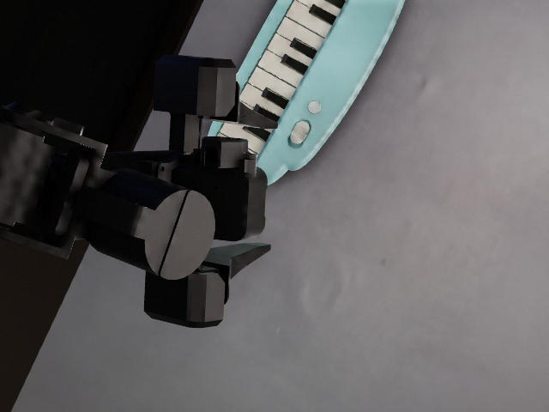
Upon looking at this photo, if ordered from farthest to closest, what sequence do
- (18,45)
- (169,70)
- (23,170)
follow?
(18,45) > (169,70) > (23,170)

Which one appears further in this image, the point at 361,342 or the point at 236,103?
the point at 361,342

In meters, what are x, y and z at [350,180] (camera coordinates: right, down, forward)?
(0.060, -0.020, 1.285)

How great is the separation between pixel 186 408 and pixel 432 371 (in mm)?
197

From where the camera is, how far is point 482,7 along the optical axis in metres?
1.287

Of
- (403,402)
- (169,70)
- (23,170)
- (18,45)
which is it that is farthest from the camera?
(18,45)

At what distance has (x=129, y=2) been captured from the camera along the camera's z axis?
1.799 m

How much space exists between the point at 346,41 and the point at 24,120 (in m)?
0.343

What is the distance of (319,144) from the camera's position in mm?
1261

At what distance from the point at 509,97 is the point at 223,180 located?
1.041 ft

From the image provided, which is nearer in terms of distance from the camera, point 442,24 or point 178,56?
point 178,56

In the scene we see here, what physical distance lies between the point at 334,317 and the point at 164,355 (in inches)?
5.44

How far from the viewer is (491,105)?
4.219 feet

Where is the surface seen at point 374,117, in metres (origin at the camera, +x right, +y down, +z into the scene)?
(0.079, -0.070, 1.286)

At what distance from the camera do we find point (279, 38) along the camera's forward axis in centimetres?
126.5

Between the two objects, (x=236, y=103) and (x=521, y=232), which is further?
(x=521, y=232)

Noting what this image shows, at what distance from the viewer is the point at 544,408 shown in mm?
1283

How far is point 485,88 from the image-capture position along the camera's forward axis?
128.6 centimetres

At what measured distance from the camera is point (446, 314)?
4.212 feet

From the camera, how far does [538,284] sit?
4.212 ft

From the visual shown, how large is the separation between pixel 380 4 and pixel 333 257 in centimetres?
20.2

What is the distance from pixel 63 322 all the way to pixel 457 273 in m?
0.313

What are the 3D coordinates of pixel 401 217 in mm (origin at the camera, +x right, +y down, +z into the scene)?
(101, 9, 1285)
